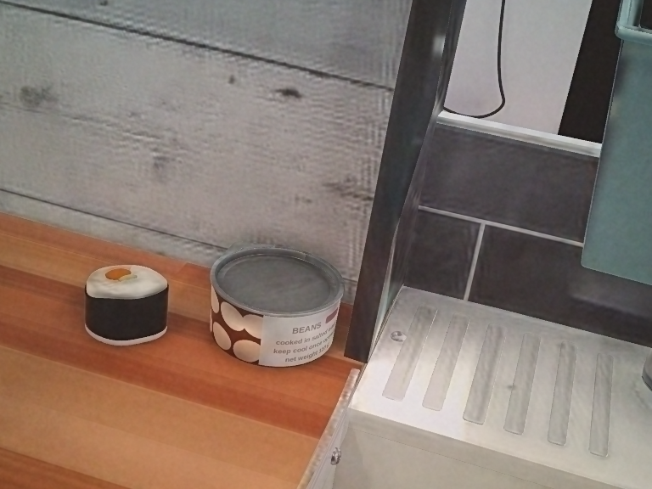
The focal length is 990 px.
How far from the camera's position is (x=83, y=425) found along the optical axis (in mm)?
405

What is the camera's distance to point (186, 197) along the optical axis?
1.675ft

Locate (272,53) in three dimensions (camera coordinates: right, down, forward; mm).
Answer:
(-25, -90, 463)

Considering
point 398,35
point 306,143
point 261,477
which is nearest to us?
point 261,477

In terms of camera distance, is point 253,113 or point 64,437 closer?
point 64,437

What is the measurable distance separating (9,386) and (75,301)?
0.07 m

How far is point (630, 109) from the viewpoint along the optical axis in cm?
41.6

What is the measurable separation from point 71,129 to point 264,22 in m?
0.12

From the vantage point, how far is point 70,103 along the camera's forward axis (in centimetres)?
50.6

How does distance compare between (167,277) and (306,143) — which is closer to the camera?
(306,143)

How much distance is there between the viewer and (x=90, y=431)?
1.320 feet

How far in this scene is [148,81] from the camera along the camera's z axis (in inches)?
19.18

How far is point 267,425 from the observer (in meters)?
0.42

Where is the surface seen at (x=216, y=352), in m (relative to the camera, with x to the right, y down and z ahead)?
(-0.051, 0.050, 0.461)

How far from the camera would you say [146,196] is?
0.52m

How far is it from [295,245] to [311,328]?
6.8 cm

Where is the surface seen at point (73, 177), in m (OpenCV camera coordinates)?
(-0.134, -0.036, 0.525)

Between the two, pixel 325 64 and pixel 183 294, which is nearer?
pixel 325 64

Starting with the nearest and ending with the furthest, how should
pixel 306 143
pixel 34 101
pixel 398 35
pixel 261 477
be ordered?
pixel 261 477 < pixel 398 35 < pixel 306 143 < pixel 34 101

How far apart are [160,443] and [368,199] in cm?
15.8

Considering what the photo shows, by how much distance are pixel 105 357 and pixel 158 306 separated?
0.108 feet

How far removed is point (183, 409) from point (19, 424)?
0.07 m

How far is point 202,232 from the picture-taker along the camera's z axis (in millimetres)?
517
